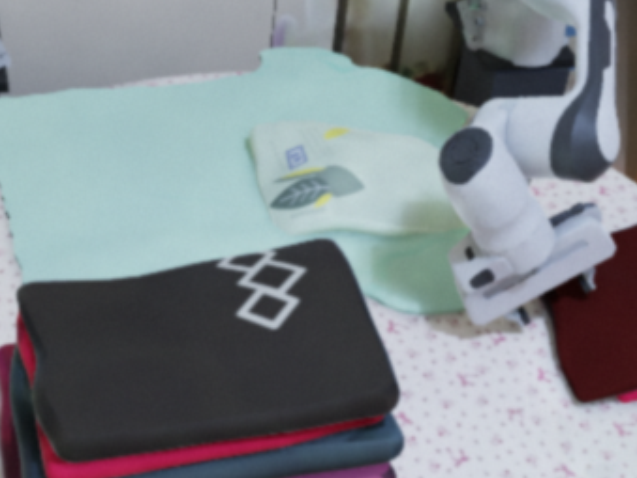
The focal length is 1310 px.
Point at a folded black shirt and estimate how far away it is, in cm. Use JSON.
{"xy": [250, 362], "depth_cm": 122.4}
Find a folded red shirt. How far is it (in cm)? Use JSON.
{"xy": [153, 460], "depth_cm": 114.9}
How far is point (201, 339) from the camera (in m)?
1.242
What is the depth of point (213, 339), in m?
1.243
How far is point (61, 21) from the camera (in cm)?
214.1
